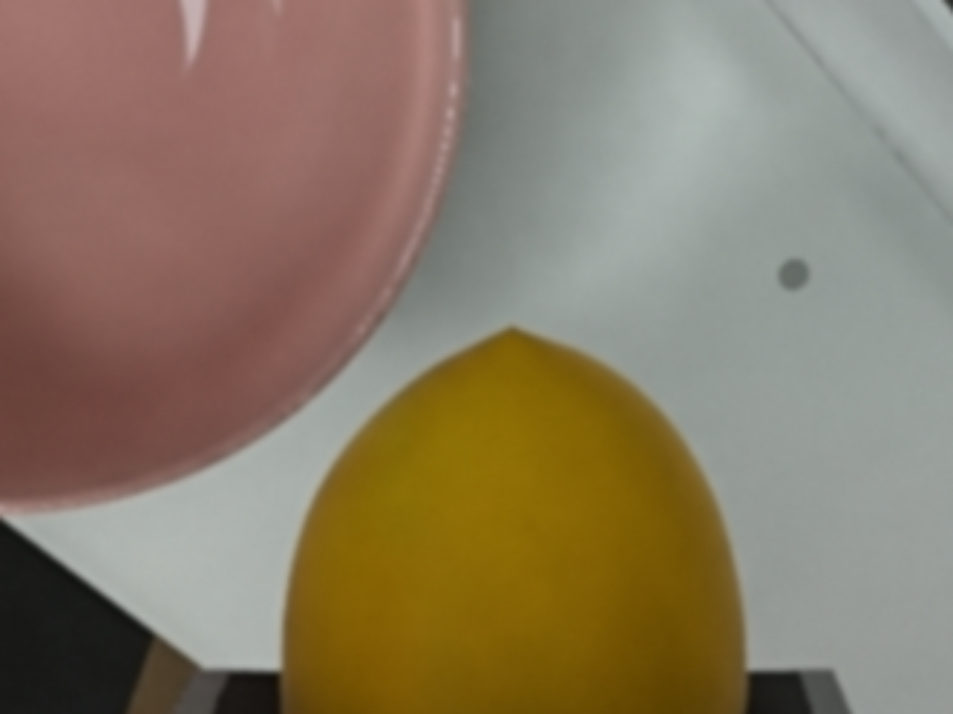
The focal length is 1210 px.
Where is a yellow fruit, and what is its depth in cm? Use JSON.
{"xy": [433, 657], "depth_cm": 12.7}
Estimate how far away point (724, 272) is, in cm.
26.4
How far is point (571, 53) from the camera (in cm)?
24.4
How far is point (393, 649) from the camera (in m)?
0.129
